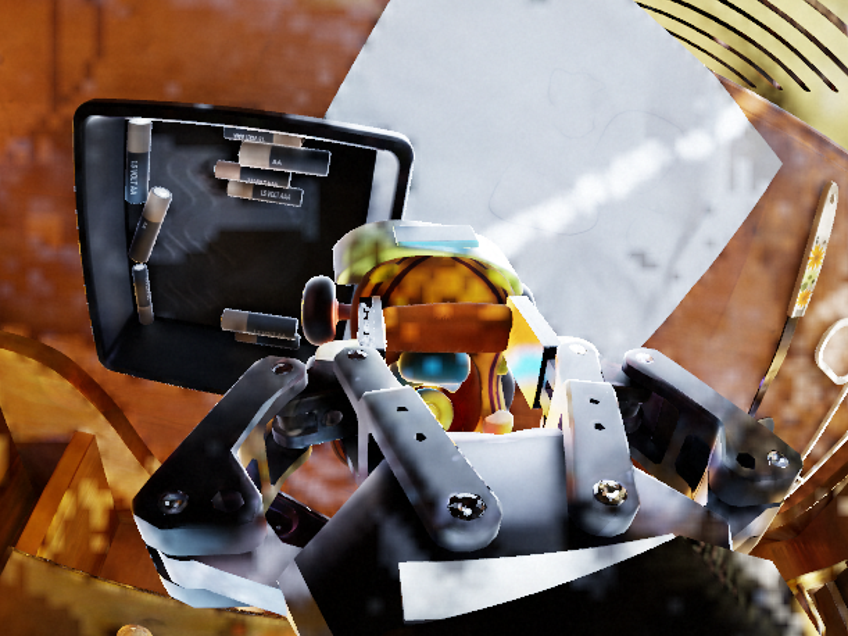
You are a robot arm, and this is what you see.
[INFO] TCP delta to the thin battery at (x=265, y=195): 8.0 cm left, 2.1 cm up and 11.5 cm forward
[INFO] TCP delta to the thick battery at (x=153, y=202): 14.6 cm left, 1.9 cm up and 11.3 cm forward
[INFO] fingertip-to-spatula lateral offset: 34.4 cm right
